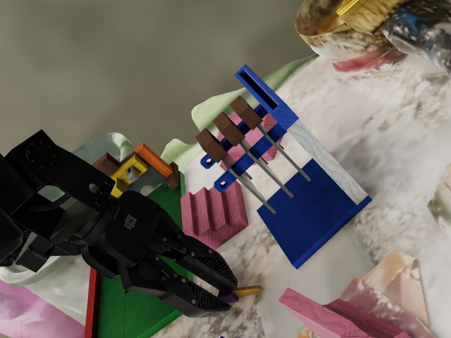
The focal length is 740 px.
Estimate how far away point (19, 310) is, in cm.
211.4
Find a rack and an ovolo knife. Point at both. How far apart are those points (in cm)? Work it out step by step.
Rack: pixel (324, 192), depth ~ 83.6 cm
Ovolo knife: pixel (246, 113), depth ~ 75.4 cm
Offset in the image plane ~ 12.0 cm
Depth offset = 83.6 - 75.4 = 8.2 cm
Distance = sqrt(offset in the image plane**2 + depth offset**2) = sqrt(12.0**2 + 8.2**2) = 14.5 cm
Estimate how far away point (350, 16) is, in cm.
86.9
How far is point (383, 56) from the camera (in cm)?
93.4
